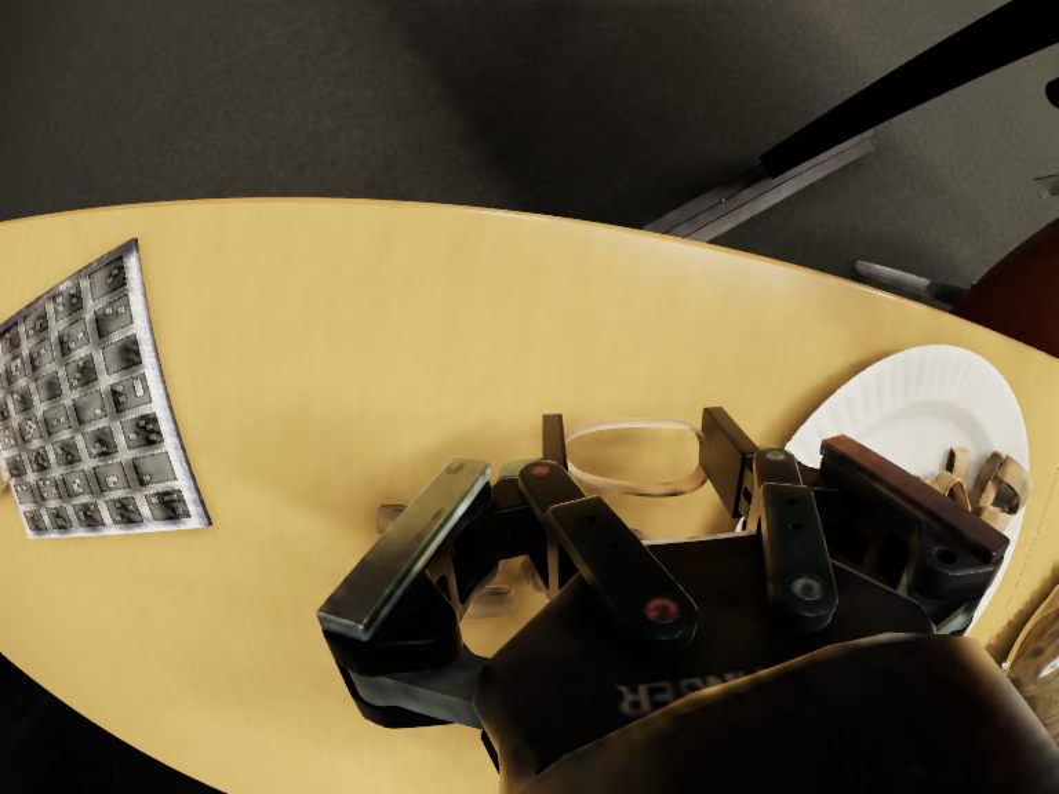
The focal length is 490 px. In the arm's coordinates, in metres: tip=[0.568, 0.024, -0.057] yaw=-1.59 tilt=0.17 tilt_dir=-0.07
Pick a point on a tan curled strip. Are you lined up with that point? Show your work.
Tan curled strip: pixel (976, 499)
Going straight down, the gripper lands at: (619, 414)
Offset right in the picture ≈ 0.222 m
Offset up in the picture ≈ -0.062 m
Picture right, in the arm's axes = (cos(yaw), sin(yaw)) = (cos(-1.59), sin(-1.59)) = (-0.019, -1.000)
Picture up, in the arm's axes = (-sin(yaw), cos(yaw)) = (1.000, -0.019)
Move = offset right × picture right + offset up × picture up = 0.222 × (-0.019, -1.000) + (-0.062) × (1.000, -0.019) = (-0.066, -0.221) m
Target = tip + move = (0.568, 0.024) + (-0.066, -0.221) = (0.502, -0.197) m
Length of the move = √((-0.066)² + (-0.221)²) = 0.231 m
Lined up (within 0.02 m)? 0.231 ≥ 0.02, so no
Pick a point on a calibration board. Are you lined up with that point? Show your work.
Calibration board: pixel (69, 418)
Going straight down, the gripper lands at: (619, 414)
Offset right in the picture ≈ -0.310 m
Offset up in the picture ≈ 0.009 m
Picture right, in the arm's axes = (cos(yaw), sin(yaw)) = (cos(-1.59), sin(-1.59)) = (-0.019, -1.000)
Picture up, in the arm's axes = (-sin(yaw), cos(yaw)) = (1.000, -0.019)
Move = offset right × picture right + offset up × picture up = -0.310 × (-0.019, -1.000) + 0.009 × (1.000, -0.019) = (0.015, 0.310) m
Target = tip + move = (0.568, 0.024) + (0.015, 0.310) = (0.583, 0.334) m
Length of the move = √(0.015² + 0.310²) = 0.310 m
Lined up (within 0.02 m)? 0.310 ≥ 0.02, so no
